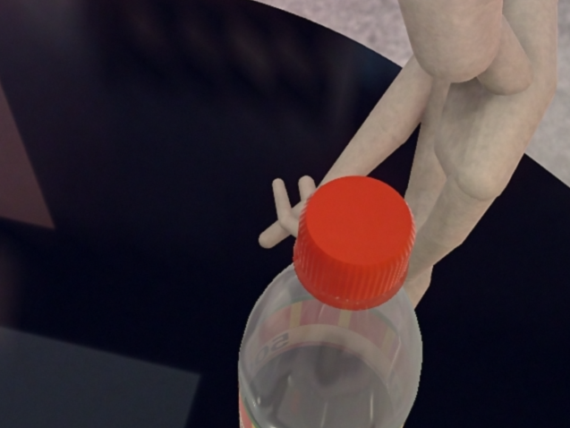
> Who's closer to the camera, the spot at (302, 241) or the cola bottle near (330, 397)?
A. the spot at (302, 241)
B. the cola bottle near (330, 397)
A
> How long would a straight line from the spot at (371, 6) to the spot at (412, 115) be?
A. 236.4 centimetres
B. 71.0 centimetres
C. 129.5 centimetres
B
> Need the closer of the spot at (535, 100) and the spot at (412, 115) to the camera.
A. the spot at (535, 100)
B. the spot at (412, 115)
A
> How far from the cola bottle near (330, 397) is the spot at (429, 50)?
A. 13.2 centimetres
B. 7.7 centimetres
A
> Is the spot at (317, 222) or is the spot at (371, 6) the farther one from the camera?
A. the spot at (317, 222)
B. the spot at (371, 6)
B
